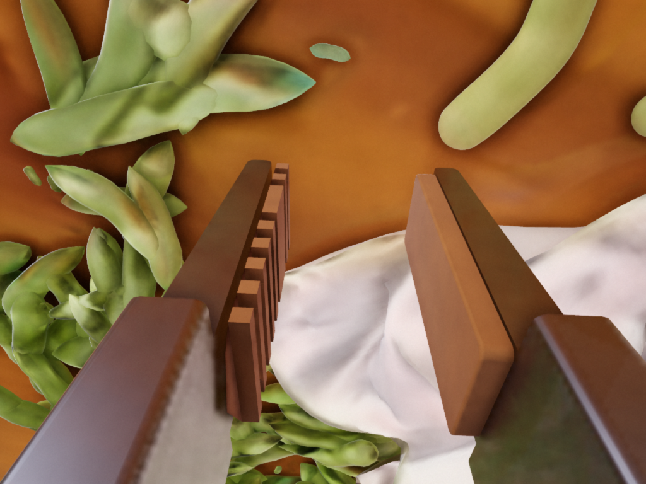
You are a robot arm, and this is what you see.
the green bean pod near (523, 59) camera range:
3 inches.
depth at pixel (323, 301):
5 inches.
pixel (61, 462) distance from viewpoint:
1 inch.
